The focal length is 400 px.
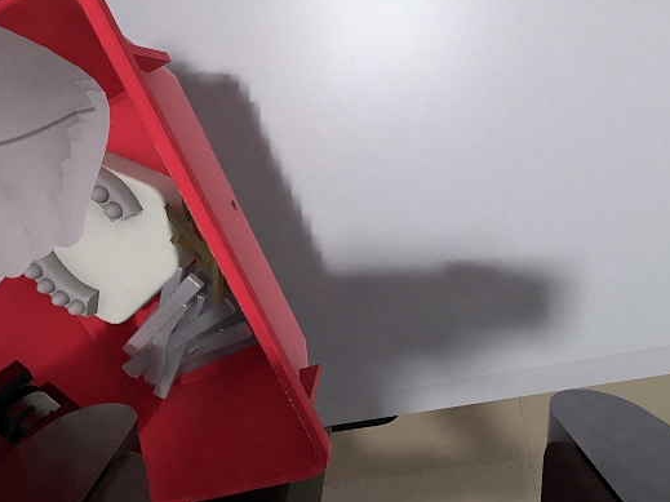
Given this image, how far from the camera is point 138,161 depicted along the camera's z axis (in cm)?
19.1

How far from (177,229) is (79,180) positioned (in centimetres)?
5.4

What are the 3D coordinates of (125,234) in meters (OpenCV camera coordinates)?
(-0.095, -0.008, 0.181)

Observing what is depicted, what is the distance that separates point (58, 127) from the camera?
0.112 m

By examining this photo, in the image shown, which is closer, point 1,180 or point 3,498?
point 3,498

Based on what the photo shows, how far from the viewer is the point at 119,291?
192mm

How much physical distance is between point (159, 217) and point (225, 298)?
50mm

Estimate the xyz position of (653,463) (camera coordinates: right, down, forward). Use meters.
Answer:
(0.058, 0.039, 0.074)

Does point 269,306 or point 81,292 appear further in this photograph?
point 81,292

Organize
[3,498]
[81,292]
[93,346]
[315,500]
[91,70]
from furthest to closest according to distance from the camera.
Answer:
1. [315,500]
2. [93,346]
3. [81,292]
4. [91,70]
5. [3,498]

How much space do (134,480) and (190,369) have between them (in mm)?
148

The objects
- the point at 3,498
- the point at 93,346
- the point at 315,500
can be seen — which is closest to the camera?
the point at 3,498

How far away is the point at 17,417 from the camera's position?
0.473 ft

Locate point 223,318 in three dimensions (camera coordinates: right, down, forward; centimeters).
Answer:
(-5.5, 3.3, 19.9)

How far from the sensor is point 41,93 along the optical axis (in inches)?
3.88

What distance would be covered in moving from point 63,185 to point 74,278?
8.0cm

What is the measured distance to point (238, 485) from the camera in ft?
0.533

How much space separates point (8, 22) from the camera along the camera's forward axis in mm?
114

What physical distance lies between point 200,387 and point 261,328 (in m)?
0.114

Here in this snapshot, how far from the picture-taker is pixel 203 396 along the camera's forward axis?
0.216 metres

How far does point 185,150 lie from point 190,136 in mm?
16

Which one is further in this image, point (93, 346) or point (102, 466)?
point (93, 346)

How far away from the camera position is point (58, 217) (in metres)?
0.135
